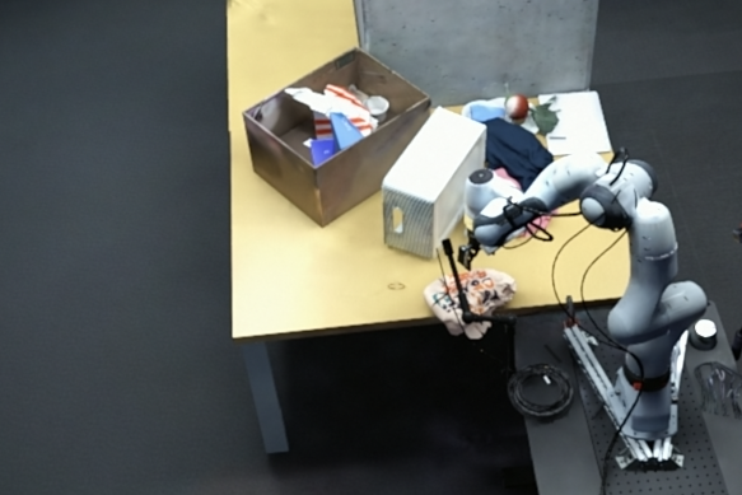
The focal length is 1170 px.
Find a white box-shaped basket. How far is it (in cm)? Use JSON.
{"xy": [425, 204], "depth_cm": 337.6}
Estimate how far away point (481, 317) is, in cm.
303.1
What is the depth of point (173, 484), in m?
3.953
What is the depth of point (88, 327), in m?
4.436
